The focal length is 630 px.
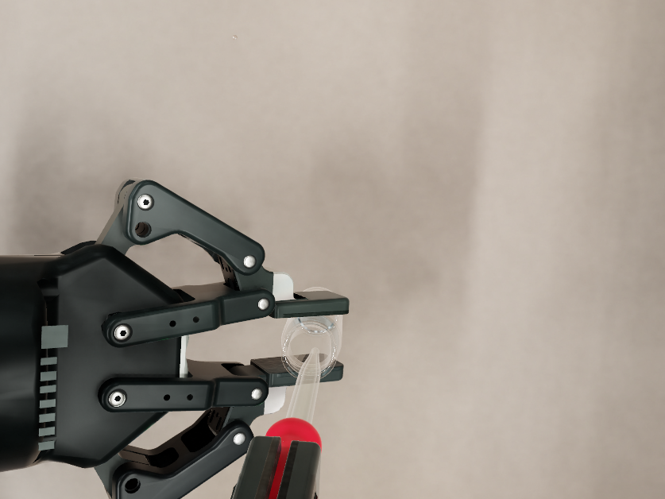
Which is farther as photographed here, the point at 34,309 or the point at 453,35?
the point at 453,35

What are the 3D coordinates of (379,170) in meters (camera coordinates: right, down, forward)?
(0.026, -0.045, 0.355)

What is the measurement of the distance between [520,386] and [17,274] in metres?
0.275

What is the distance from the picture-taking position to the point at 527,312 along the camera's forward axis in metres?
0.363

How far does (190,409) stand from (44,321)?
0.068 metres

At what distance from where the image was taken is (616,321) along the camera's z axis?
36.2cm

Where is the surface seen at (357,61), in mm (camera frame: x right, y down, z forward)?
(14, -104, 348)

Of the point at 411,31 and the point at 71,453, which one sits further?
the point at 411,31

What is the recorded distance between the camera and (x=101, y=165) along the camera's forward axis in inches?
14.18

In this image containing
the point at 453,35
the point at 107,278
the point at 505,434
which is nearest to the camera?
the point at 107,278

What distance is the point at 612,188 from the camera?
0.353 meters

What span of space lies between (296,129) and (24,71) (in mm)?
159

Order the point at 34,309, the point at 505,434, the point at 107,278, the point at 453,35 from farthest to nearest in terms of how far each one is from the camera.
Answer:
the point at 505,434, the point at 453,35, the point at 107,278, the point at 34,309

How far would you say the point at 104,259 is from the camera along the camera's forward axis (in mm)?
227

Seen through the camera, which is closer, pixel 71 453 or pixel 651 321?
pixel 71 453

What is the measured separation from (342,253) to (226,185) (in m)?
0.076

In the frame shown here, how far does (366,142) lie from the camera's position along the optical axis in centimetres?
35.4

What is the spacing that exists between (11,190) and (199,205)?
4.31 inches

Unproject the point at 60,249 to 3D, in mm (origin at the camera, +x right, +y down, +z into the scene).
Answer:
(-158, 0, 367)

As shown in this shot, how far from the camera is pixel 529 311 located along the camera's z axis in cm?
36.3

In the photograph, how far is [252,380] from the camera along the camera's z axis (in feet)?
0.858

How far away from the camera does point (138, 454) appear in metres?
0.259

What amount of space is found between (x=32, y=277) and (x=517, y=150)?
0.256m
